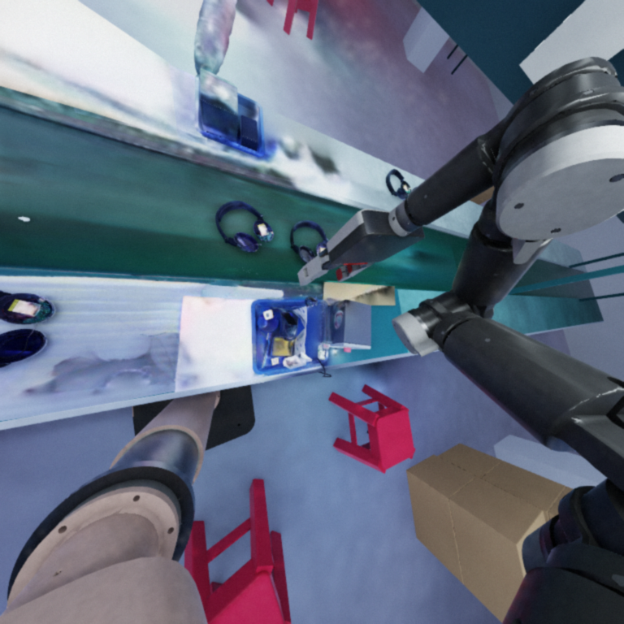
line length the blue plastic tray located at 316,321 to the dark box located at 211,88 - 33 inches
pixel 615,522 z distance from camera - 5 inches
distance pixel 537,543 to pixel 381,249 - 15 inches
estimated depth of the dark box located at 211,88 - 23 inches
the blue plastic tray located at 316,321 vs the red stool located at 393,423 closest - the blue plastic tray
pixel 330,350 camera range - 28 inches
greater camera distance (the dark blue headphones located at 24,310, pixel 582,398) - the dark blue headphones located at 24,310
